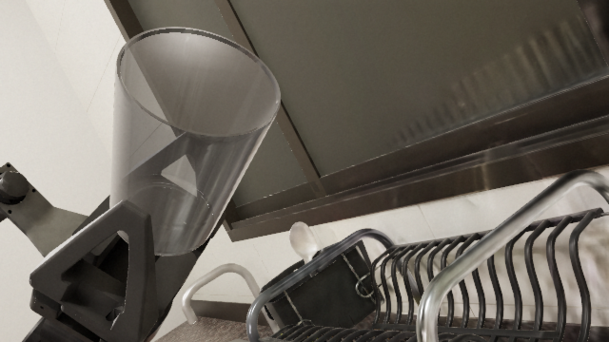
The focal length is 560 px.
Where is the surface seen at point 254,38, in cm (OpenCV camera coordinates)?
(-9.4, -24.9, 106.0)

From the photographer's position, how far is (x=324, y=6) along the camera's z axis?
86.3cm

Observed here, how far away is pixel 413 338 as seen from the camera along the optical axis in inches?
19.85

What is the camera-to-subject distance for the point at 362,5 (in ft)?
2.62

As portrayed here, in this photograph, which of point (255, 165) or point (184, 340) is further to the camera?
point (184, 340)

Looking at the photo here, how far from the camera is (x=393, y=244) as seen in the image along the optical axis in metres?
0.90

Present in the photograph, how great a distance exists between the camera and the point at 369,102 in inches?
34.56

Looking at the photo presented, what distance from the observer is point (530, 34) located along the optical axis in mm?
615

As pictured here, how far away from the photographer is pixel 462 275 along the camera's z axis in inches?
17.42

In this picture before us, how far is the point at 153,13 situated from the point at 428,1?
863mm

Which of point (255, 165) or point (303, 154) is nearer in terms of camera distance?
point (303, 154)

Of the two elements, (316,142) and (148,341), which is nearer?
(148,341)

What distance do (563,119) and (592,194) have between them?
8.8 centimetres

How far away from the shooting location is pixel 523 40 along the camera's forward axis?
2.047 feet

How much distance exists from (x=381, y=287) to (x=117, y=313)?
768 mm

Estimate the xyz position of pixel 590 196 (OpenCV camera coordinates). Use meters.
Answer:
(0.302, 0.027, 0.595)

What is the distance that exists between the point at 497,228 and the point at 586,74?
0.23 meters
